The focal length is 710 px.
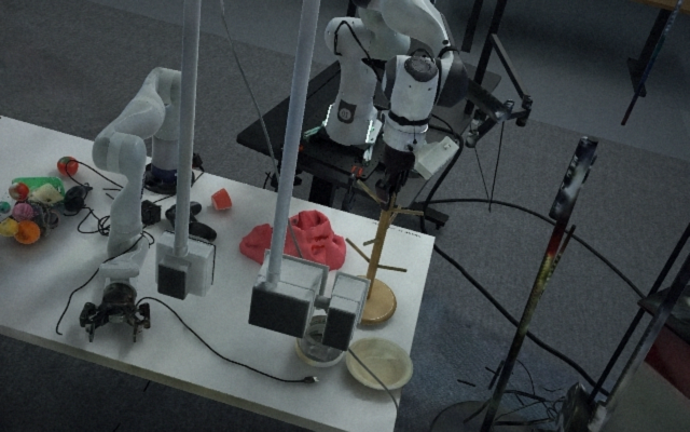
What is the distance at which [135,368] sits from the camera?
61.02 inches

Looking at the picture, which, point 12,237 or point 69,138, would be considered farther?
point 69,138

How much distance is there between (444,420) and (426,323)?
498mm

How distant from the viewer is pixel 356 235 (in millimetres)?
2047

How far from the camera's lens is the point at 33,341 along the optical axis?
5.180ft

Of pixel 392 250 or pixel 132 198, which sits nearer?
pixel 132 198

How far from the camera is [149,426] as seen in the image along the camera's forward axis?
2.278 m

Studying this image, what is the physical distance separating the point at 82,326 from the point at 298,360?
48.6 centimetres

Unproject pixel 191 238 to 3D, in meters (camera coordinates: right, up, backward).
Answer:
(-0.290, -0.042, -1.339)

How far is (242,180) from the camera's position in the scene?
3450 mm

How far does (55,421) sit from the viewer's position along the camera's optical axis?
223.4 centimetres

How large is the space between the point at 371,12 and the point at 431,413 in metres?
1.400

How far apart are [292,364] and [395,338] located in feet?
0.900

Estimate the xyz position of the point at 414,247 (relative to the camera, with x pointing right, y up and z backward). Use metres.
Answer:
(0.201, -0.092, -2.049)

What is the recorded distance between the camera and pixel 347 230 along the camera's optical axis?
6.760 ft

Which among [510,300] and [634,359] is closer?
[634,359]

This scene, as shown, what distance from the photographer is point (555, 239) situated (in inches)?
71.91
